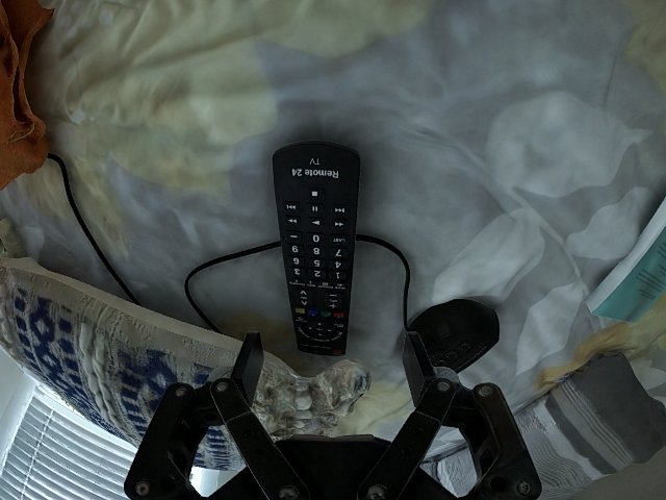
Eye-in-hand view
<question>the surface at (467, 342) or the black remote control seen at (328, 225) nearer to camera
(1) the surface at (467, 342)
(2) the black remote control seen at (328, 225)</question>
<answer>(2)</answer>
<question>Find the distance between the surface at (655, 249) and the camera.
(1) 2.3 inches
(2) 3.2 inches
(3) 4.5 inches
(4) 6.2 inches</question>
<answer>(4)</answer>
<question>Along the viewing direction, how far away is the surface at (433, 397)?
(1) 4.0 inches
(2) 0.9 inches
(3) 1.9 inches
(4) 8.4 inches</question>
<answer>(1)</answer>
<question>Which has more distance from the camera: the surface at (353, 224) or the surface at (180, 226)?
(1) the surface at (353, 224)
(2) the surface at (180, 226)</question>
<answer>(2)</answer>
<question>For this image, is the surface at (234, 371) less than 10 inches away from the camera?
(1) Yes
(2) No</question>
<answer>(1)</answer>
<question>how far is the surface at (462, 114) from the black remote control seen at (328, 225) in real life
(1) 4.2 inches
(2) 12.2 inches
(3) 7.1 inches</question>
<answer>(1)</answer>
